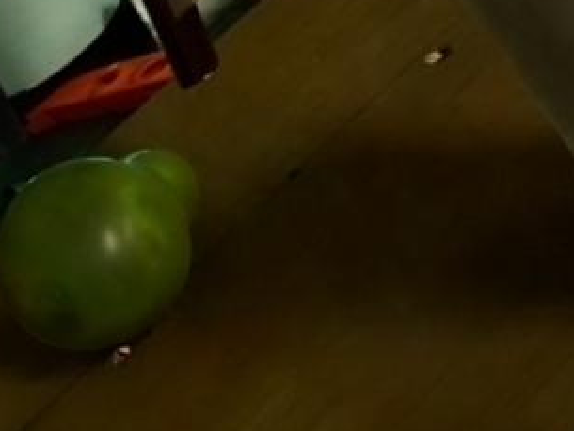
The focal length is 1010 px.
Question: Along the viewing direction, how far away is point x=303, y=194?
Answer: 35.6 cm

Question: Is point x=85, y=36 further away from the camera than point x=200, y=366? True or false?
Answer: true

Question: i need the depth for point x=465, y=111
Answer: 34.3 cm

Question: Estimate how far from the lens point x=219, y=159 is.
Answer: 40.7 cm

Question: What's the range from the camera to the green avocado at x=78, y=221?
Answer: 30.8 cm

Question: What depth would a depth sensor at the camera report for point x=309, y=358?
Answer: 29.4 cm

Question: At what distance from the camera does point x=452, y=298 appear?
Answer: 28.2 cm

